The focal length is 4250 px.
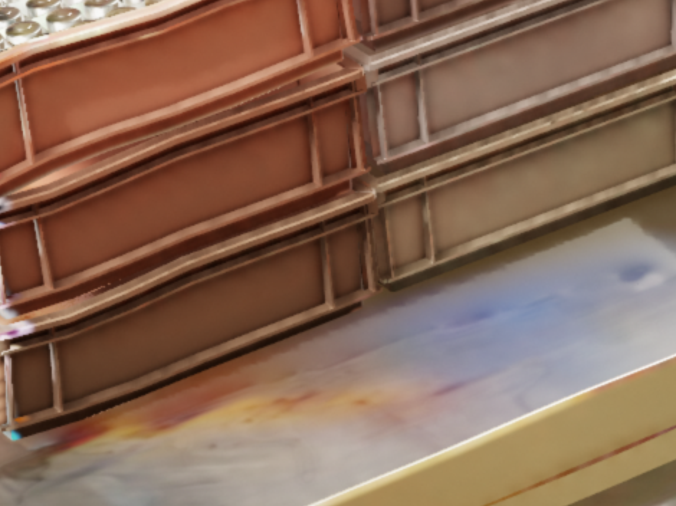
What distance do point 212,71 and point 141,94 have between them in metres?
0.072

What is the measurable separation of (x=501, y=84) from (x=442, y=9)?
117mm

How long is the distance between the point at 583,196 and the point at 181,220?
44.8 cm

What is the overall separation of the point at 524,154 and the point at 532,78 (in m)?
0.073

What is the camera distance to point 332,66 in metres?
3.888

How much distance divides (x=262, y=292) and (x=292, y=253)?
0.045m

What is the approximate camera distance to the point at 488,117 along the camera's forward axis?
3.971m

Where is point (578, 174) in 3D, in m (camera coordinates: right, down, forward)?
(0.230, -0.075, 4.062)

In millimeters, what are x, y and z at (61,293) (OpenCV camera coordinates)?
(-247, 37, 3789)

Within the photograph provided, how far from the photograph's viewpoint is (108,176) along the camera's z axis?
3.767 meters

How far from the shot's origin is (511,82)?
3.977 metres

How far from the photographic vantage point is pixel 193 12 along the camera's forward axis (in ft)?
12.296

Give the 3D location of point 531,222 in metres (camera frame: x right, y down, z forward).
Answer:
(0.184, -0.029, 4.048)

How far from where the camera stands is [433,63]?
3.903 meters

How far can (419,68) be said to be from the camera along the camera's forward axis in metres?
3.896

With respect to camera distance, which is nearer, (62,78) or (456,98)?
(62,78)

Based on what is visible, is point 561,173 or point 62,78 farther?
point 561,173

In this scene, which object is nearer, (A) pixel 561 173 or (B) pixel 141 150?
(B) pixel 141 150

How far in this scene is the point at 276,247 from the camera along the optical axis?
12.756 feet

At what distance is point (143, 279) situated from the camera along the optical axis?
382.0cm

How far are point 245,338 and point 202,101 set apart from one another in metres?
0.257
